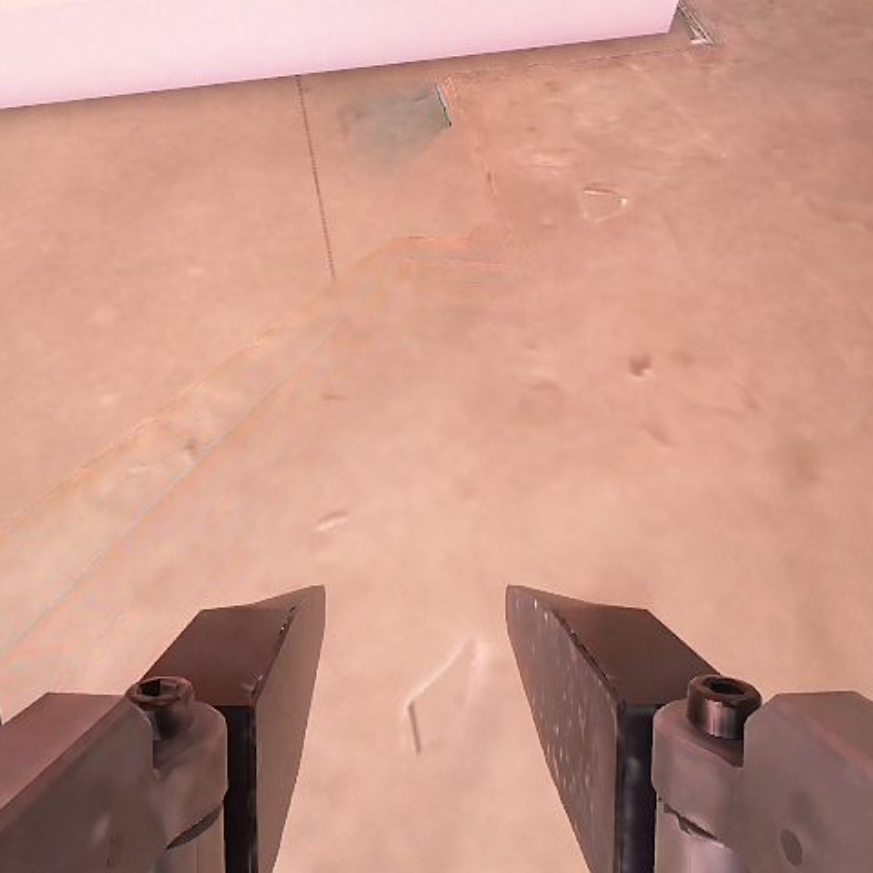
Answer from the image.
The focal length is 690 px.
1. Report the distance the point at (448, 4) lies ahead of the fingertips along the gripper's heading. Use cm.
About 18.4 cm.
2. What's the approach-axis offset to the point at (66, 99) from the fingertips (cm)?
About 18.3 cm.
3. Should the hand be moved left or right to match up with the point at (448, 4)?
Right.
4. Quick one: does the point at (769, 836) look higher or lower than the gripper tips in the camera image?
Lower.
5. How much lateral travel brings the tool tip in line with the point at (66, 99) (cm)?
14.2 cm left.
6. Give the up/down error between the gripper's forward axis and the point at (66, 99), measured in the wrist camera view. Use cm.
15.8 cm up.
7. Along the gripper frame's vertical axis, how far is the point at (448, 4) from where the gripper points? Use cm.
19.7 cm up.
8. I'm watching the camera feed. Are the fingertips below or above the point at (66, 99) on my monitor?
Below.
